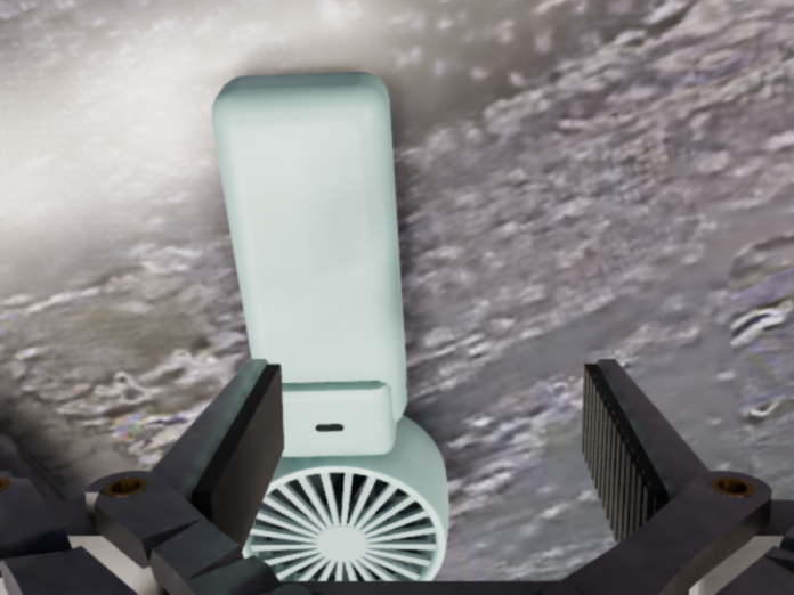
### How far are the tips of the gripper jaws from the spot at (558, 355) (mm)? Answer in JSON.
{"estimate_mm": 87}

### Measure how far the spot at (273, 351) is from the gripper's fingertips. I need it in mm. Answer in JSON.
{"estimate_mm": 65}

